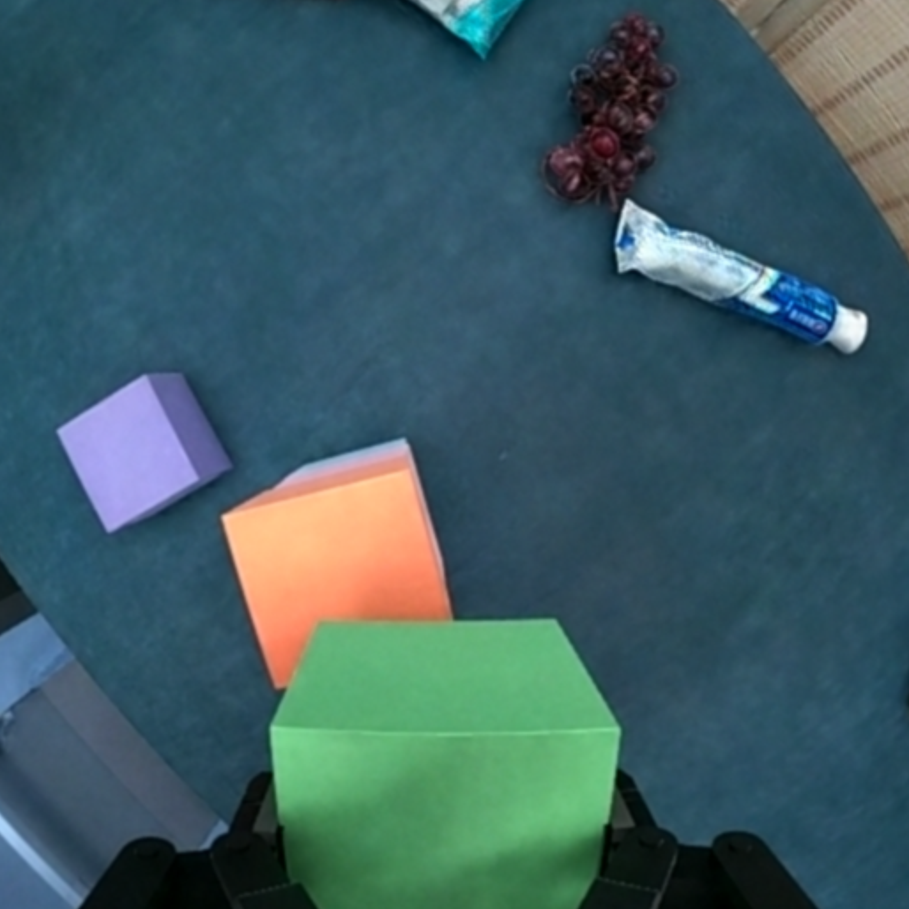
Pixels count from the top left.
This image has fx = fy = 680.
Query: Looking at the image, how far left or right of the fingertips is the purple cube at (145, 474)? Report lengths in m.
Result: Left: 0.167 m.
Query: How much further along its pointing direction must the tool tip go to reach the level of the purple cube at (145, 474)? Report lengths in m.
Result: 0.214 m.
